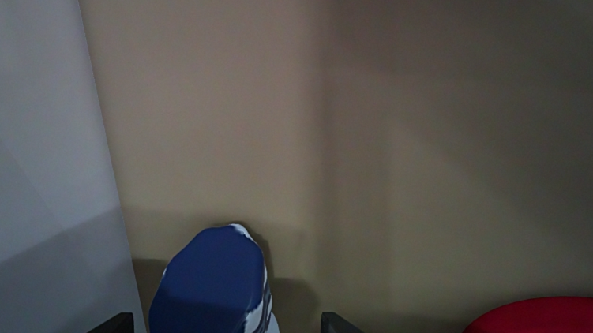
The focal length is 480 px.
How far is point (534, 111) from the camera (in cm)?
7.2
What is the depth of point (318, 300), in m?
0.111
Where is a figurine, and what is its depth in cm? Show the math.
Location: (229, 278)
Opposite edges: (149, 332), (271, 307)
Size in pixels = √((271 − 149)² + (332 − 307)²) = 125 px
True size ≈ 2.5 cm
Distance = focal length × true size / size in pixels = 480 × 2.5 / 125 = 9.6 cm
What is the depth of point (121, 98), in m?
0.098
